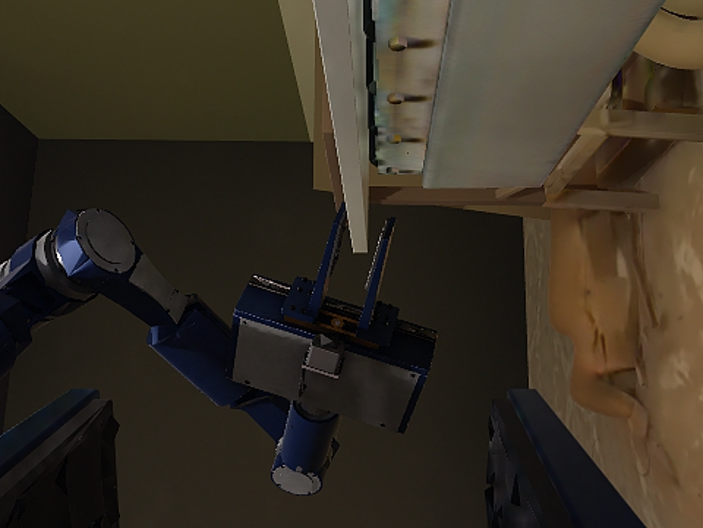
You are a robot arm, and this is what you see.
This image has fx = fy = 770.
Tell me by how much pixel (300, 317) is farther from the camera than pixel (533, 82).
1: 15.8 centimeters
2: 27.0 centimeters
2
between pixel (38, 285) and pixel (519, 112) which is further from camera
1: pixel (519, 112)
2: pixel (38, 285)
2
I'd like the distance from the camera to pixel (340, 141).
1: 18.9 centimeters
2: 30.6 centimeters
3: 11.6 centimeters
2
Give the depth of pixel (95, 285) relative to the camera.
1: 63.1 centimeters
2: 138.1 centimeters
1
